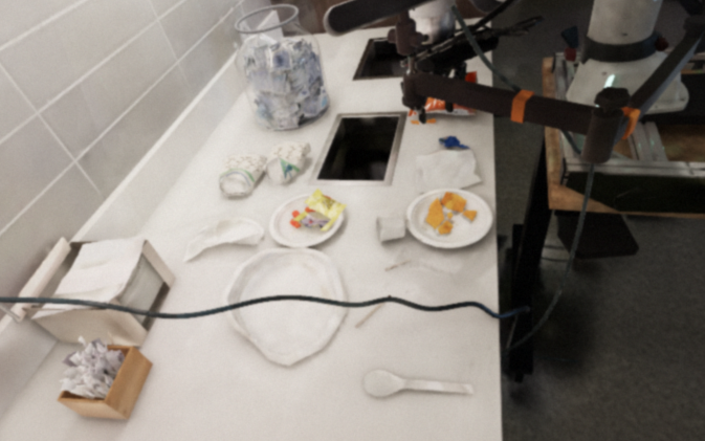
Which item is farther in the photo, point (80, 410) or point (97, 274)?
point (97, 274)

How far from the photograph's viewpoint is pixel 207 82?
1148mm

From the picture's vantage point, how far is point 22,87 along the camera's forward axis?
2.164 ft

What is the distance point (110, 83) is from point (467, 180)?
2.472 ft

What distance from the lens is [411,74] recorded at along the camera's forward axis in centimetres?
52.1

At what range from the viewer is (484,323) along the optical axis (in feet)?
2.025

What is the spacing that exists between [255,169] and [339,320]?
1.448 ft

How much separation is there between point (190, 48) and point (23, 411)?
2.876 ft

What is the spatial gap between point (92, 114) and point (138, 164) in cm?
14.4

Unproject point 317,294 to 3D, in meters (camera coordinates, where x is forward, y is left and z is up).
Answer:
(0.683, 0.058, -0.124)

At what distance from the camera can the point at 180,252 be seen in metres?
0.825

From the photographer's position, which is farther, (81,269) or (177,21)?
(177,21)

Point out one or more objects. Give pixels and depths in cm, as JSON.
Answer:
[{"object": "large jar", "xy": [296, 74], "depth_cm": 98.2}, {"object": "small box", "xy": [103, 386], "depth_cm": 57.3}, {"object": "small white plate", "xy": [286, 229], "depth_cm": 82.0}]

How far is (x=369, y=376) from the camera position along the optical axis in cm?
57.8

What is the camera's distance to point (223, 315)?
0.698 meters

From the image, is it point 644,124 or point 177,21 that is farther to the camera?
point 177,21

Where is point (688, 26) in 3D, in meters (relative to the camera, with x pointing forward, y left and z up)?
(0.510, -0.398, 0.230)

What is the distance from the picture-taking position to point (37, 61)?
682 mm
